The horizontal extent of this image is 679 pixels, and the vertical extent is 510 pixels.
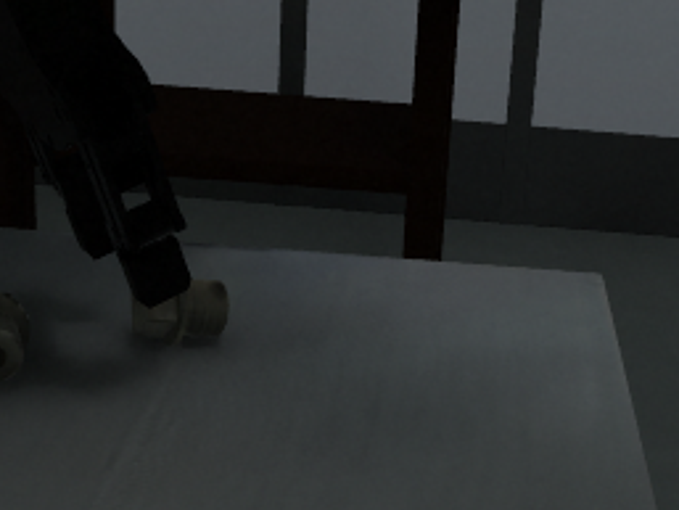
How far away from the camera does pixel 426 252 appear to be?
172.6 centimetres

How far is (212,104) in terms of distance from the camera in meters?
2.01

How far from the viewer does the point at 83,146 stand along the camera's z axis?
1.417 feet

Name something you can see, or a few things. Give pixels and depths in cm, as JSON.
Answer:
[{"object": "wooden armchair", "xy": [376, 144], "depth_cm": 183.6}]

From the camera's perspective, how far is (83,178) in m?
0.49

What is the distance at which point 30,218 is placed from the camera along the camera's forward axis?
5.846 feet

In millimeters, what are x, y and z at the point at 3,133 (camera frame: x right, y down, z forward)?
(-392, -142, 1736)

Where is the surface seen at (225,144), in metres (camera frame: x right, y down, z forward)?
(-0.138, -0.136, 1.794)

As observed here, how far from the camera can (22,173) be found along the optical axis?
1.75 m

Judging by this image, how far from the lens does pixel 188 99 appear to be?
203.0cm

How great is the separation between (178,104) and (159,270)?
155.9 centimetres

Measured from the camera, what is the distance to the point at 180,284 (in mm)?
462
